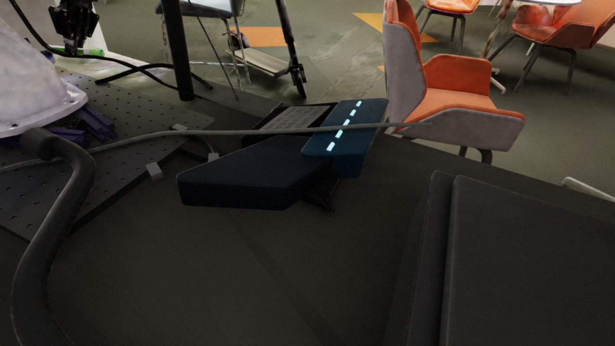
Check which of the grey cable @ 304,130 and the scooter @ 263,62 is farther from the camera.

scooter

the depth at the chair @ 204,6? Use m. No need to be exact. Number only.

1.62

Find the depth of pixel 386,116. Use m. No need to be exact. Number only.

2.22

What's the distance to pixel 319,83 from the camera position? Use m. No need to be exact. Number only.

2.52

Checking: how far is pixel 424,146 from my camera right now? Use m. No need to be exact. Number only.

0.57

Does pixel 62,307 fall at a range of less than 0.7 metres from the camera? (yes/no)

Yes.

